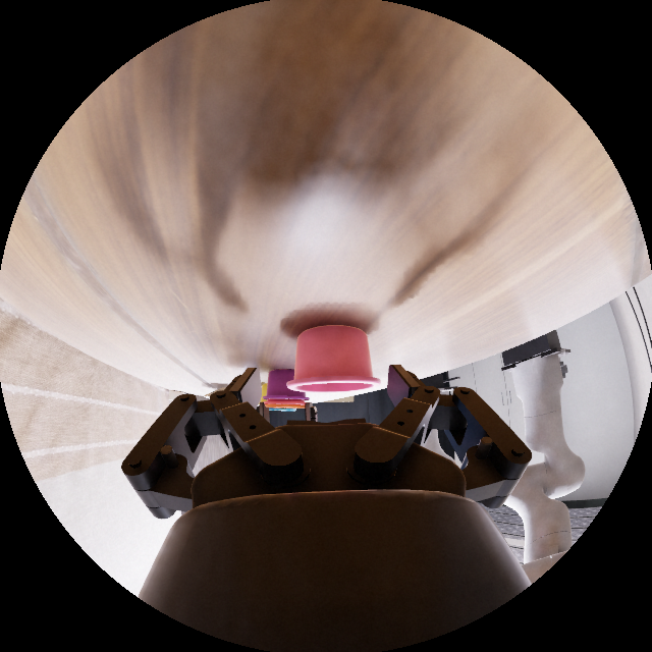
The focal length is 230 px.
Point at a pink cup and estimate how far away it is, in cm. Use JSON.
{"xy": [337, 356], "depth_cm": 15.2}
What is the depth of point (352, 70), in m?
0.028
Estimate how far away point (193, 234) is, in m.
0.076
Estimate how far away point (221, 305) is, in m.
0.133
